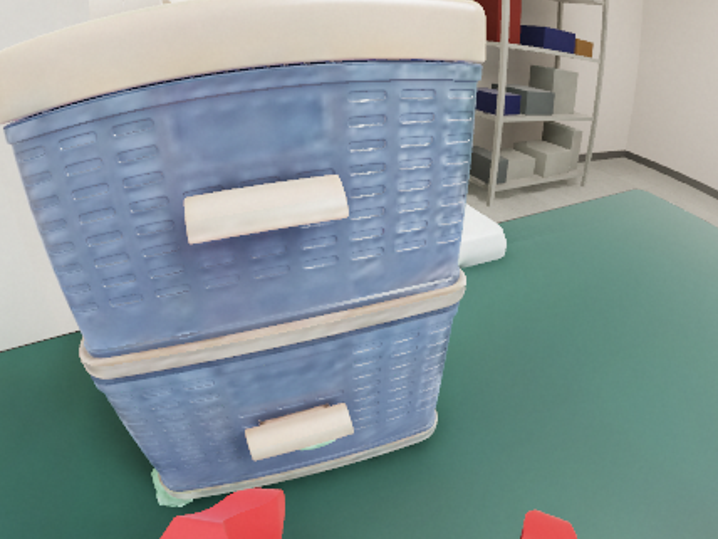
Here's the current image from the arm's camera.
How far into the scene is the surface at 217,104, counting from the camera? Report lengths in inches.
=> Its depth is about 3.0 in.
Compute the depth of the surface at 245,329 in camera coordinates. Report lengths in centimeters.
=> I'd say 10.9 cm.
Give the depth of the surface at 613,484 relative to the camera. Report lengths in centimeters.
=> The surface at 613,484 sits about 13.7 cm away.
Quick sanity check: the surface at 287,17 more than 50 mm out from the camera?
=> Yes
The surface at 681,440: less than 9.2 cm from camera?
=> No
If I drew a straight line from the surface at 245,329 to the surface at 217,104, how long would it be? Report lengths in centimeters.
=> 6.1 cm
